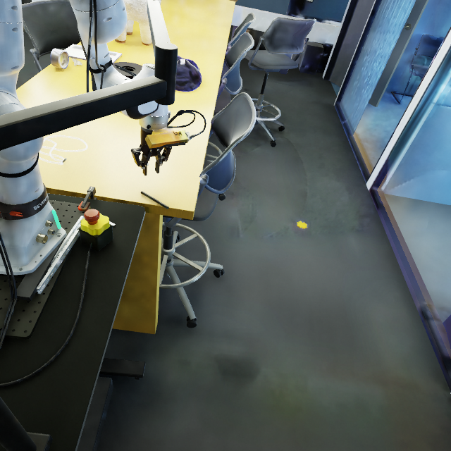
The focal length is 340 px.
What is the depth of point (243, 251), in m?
2.435
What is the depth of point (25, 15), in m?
1.928
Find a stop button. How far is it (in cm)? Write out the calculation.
Position in the image: (103, 232)
Edge pixels: (80, 221), (112, 239)
Apparent span = sqrt((112 - 80)^2 + (239 - 221)^2) = 37 px
Actual span ≈ 10.9 cm
Depth = focal length * actual span / apparent span = 340 * 10.9 / 37 = 100.2 cm
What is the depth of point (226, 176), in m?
1.451
